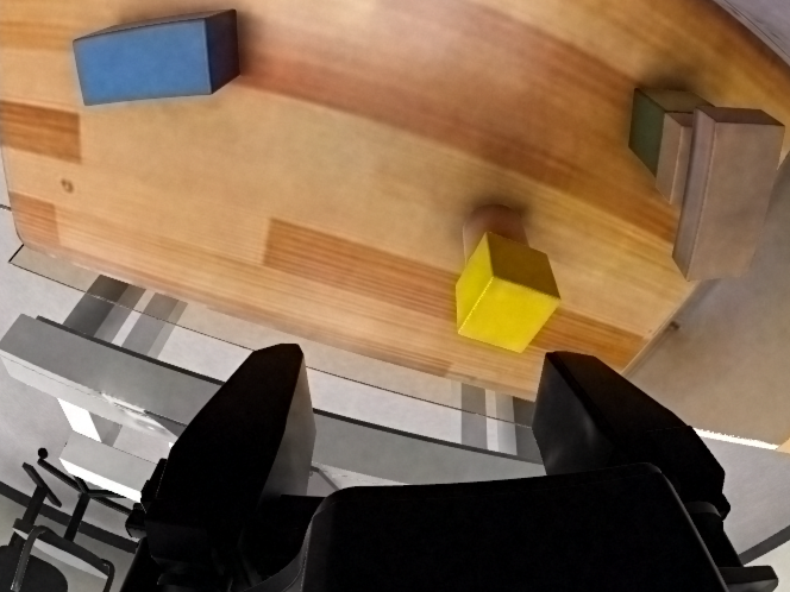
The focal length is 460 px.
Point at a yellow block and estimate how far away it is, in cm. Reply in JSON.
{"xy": [511, 281], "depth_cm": 14.8}
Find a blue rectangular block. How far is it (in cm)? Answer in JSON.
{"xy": [162, 64], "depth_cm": 13.3}
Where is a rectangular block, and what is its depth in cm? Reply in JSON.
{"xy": [714, 171], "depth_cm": 11.0}
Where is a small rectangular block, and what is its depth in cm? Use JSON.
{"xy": [671, 140], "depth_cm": 12.7}
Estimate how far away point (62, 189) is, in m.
0.20
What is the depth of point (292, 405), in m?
0.08
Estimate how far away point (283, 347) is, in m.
0.10
